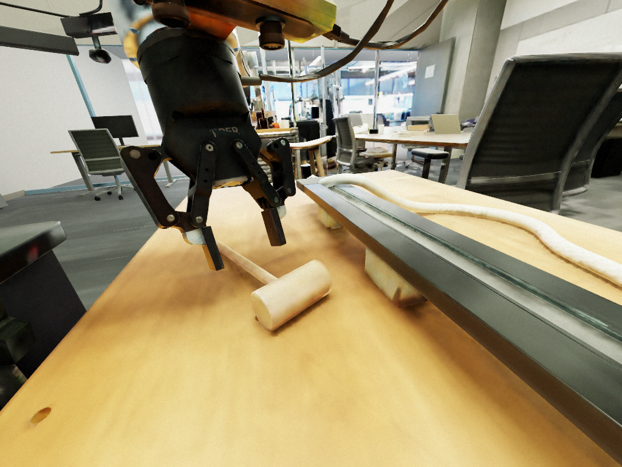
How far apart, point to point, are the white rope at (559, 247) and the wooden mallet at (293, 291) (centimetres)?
28.5 cm

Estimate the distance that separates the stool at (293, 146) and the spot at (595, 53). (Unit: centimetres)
119.4 cm

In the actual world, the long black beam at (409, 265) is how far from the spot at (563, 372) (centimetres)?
7.9 cm

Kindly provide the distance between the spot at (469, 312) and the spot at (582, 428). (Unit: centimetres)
4.6 cm

